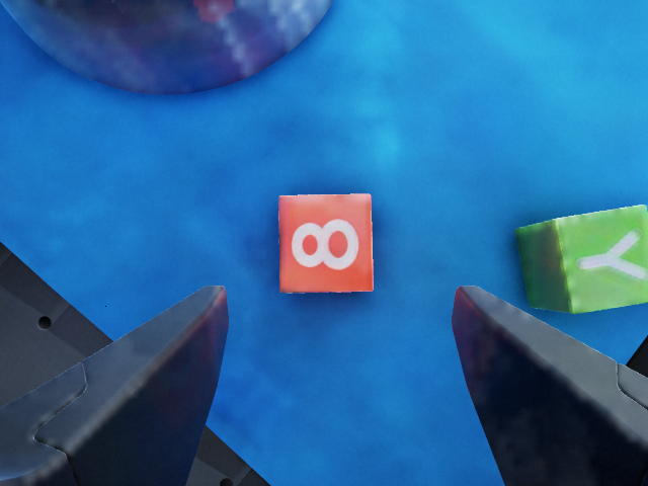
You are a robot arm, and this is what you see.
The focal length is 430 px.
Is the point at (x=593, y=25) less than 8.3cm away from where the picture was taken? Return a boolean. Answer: false
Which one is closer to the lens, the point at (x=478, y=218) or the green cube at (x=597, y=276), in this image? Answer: green cube at (x=597, y=276)
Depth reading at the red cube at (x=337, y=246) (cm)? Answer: 13.3
